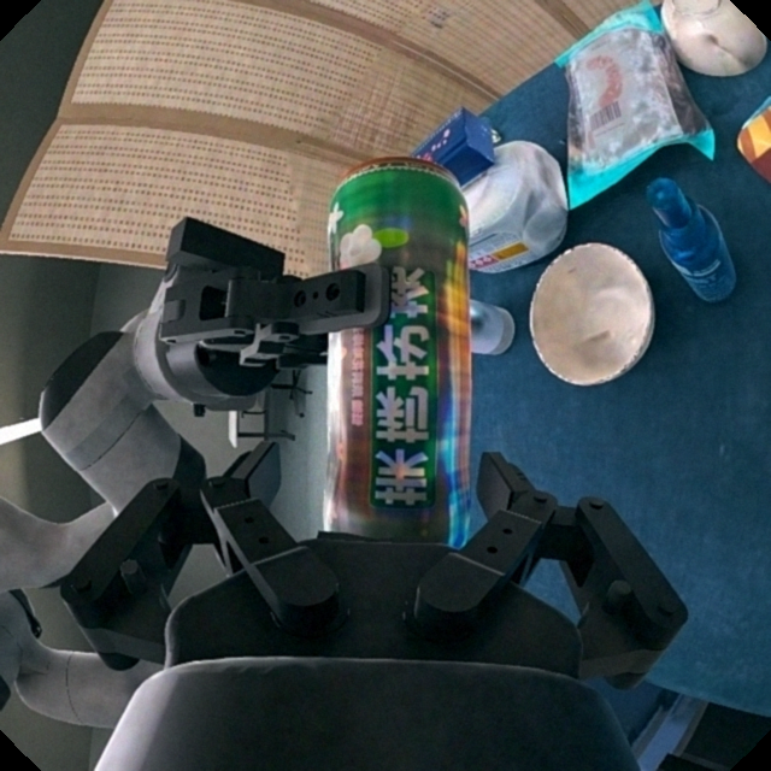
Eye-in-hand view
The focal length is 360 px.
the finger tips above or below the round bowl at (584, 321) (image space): below
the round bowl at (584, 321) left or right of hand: right
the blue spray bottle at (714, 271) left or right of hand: right
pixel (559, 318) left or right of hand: right
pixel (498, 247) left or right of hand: right
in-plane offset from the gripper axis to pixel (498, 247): right 4 inches, then up 5 inches
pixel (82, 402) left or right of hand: left
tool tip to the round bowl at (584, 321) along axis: 6 inches
